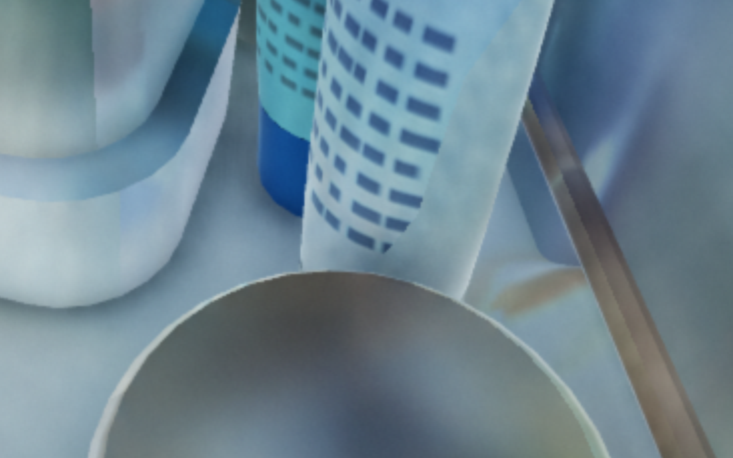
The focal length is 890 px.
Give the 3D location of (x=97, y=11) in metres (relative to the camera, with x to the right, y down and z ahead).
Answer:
(-0.039, -0.032, 0.130)

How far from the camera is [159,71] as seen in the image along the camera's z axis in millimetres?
153

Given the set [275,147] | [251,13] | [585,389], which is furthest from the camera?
[251,13]

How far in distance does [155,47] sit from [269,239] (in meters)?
0.048

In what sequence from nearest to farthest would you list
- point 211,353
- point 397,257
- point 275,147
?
point 211,353 < point 397,257 < point 275,147

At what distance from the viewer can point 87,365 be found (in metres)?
0.152

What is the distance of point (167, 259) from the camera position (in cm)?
16.9

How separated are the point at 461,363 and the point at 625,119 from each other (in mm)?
69

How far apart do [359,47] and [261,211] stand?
72mm

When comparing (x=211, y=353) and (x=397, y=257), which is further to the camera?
(x=397, y=257)

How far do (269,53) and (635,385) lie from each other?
85 mm

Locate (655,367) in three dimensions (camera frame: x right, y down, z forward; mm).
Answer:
(45, 22, 139)

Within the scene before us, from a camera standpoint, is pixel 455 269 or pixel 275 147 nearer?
pixel 455 269

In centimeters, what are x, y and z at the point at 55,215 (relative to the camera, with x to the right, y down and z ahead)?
(-5.0, -0.2, 14.2)

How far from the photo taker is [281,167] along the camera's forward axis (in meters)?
0.176

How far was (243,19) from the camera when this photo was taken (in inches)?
8.59

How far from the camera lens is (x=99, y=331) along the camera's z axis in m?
0.157

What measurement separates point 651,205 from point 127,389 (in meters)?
0.090

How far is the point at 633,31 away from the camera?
0.154 metres

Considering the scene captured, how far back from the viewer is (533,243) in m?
0.192

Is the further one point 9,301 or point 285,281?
point 9,301

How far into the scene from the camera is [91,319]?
0.159 metres

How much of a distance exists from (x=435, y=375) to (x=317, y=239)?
0.039 metres
